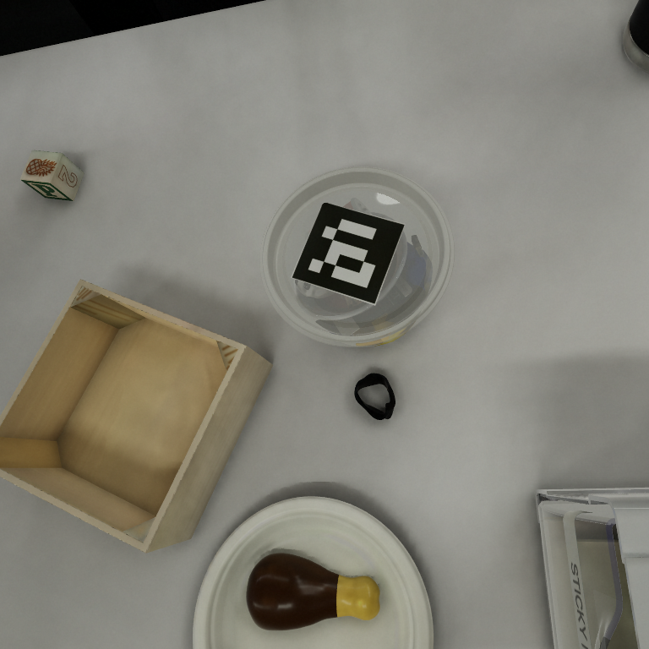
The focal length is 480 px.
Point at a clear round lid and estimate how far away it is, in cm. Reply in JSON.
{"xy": [362, 283], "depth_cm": 29.2}
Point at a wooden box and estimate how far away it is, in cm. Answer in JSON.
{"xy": [168, 422], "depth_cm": 35.4}
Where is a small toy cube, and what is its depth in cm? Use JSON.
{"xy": [44, 179], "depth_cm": 39.9}
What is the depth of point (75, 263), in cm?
40.7
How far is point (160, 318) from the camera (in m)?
0.316
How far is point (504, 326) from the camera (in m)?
0.350
